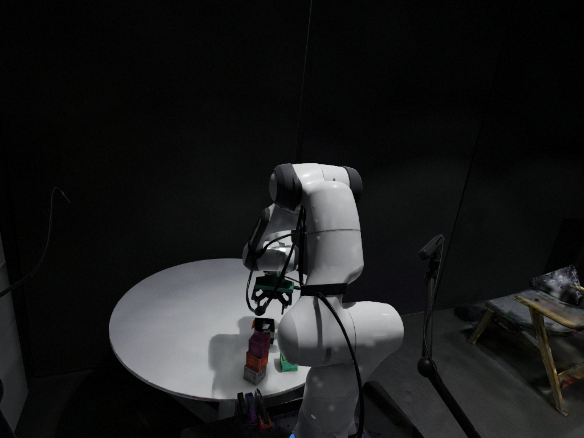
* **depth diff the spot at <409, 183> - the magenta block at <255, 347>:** 1.40 m
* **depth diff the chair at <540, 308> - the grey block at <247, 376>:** 1.09 m
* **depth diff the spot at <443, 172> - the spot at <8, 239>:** 0.98 m
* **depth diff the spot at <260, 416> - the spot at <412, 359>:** -1.57 m
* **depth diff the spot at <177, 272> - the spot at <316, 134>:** -0.30 m
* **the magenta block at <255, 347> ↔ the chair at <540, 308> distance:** 2.07 m
